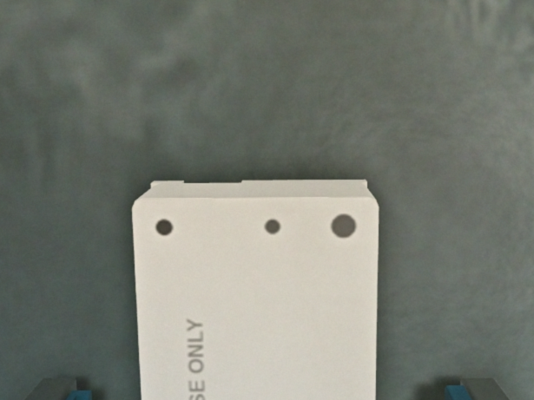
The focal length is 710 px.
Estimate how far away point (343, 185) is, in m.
0.119
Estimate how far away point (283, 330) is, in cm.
11.1
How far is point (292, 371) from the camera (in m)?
0.112
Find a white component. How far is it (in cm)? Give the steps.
Pixel: (222, 255)
Edge pixels: (139, 366), (375, 366)
Apparent size = 375 - 139 = 236 px
Physical size ≈ 3.7 cm
Distance from the camera = focal length * physical size / apparent size = 710 * 3.7 / 236 = 11.1 cm
